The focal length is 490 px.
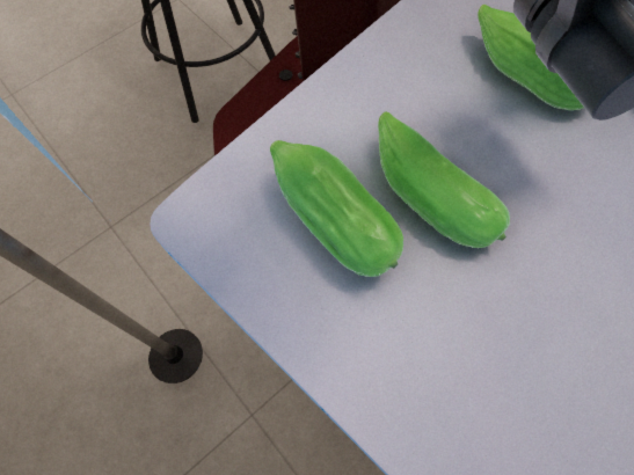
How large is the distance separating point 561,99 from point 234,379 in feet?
2.903

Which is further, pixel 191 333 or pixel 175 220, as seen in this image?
pixel 191 333

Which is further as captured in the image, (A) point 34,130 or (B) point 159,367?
(A) point 34,130

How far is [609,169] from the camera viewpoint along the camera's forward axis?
15.89 inches

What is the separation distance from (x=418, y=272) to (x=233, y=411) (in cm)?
79.9

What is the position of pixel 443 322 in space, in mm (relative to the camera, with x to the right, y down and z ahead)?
(93, 63, 358)

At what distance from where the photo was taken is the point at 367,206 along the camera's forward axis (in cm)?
34.5

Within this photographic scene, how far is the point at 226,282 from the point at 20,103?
4.634 ft

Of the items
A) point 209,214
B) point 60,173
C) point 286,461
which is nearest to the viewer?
point 209,214

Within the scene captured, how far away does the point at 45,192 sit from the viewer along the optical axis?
1.314 m

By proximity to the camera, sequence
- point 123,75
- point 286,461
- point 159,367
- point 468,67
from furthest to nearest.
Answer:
point 123,75
point 159,367
point 286,461
point 468,67

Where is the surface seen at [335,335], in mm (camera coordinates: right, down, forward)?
(14, 72, 359)

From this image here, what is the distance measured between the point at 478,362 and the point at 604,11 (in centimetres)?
23.4

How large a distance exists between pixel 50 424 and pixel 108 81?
0.965 m

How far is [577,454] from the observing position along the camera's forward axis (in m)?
0.316

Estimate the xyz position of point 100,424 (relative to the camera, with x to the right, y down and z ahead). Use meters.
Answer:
(-0.461, 0.398, 1.055)

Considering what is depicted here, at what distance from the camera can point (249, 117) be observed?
96.8 centimetres

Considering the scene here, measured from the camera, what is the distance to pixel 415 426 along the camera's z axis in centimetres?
32.9

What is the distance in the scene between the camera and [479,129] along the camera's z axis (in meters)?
0.429

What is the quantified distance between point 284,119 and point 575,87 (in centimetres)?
24.1

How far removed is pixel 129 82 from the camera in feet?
4.806

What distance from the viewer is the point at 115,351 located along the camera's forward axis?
3.674 feet

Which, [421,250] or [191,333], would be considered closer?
[421,250]
